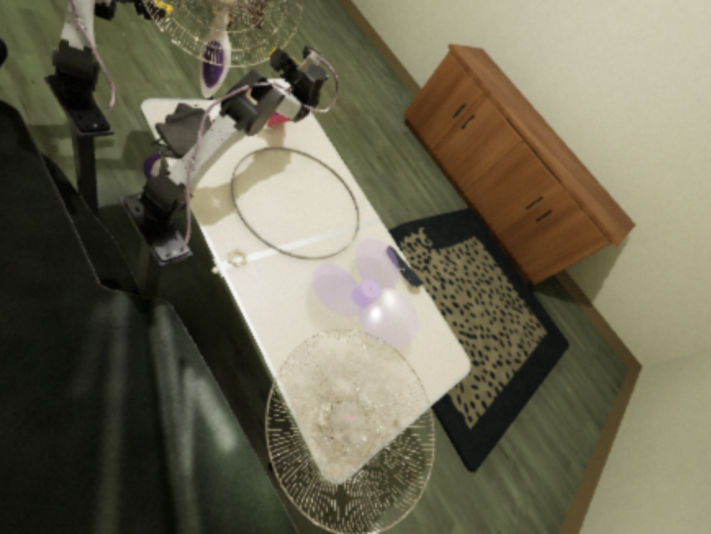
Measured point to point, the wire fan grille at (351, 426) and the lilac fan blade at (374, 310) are 32 centimetres apart.
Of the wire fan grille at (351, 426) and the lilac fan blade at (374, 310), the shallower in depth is the wire fan grille.
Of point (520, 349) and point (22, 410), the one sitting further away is point (520, 349).
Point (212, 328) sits 142 centimetres from the camera.
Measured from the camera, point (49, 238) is 94 centimetres away.
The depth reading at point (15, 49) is 157 centimetres.
